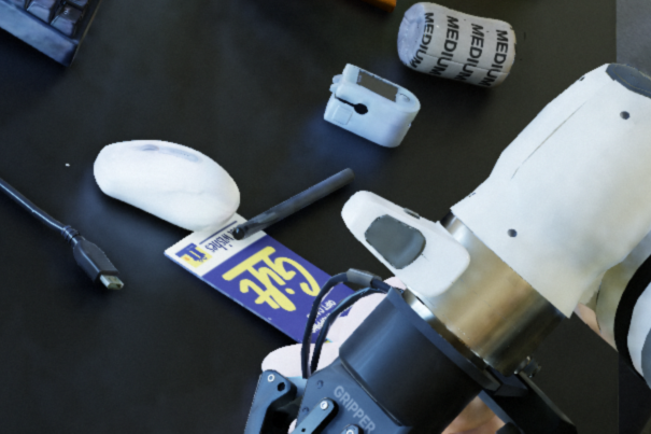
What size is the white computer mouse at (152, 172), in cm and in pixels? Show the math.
Real size ≈ 9.7 cm
Edge pixels: (101, 150), (236, 210)
Apparent size = √((236 − 101)² + (210 − 150)²) = 148 px
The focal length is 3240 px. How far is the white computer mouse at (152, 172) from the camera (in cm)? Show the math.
Depth = focal length × real size / apparent size = 3240 × 9.7 / 148 = 212.4 cm
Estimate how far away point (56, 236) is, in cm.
204.7
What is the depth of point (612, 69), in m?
1.778
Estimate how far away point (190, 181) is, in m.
2.097
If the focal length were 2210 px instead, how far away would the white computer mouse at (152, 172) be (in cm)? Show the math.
Depth = focal length × real size / apparent size = 2210 × 9.7 / 148 = 144.8 cm
